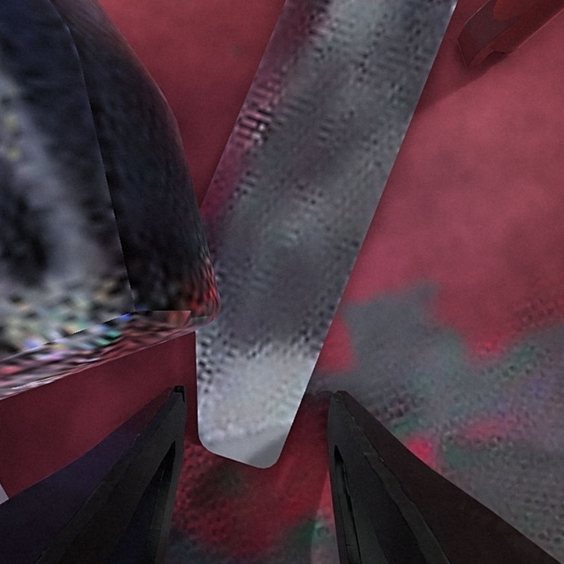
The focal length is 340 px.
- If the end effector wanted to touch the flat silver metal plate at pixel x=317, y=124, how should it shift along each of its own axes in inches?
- Right: 0.6 inches, up: 2.8 inches and forward: 1.0 inches
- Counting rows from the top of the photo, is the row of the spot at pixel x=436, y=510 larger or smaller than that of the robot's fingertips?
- Larger
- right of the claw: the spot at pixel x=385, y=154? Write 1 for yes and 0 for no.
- 1
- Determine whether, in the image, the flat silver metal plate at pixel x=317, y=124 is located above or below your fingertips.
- Above
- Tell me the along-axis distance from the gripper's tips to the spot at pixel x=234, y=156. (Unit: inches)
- 0.8 inches
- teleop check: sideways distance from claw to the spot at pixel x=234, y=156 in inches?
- Left: 0.3 inches
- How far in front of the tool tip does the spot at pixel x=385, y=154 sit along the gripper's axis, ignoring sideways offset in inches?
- 0.8 inches
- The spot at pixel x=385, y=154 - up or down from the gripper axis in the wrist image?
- Up
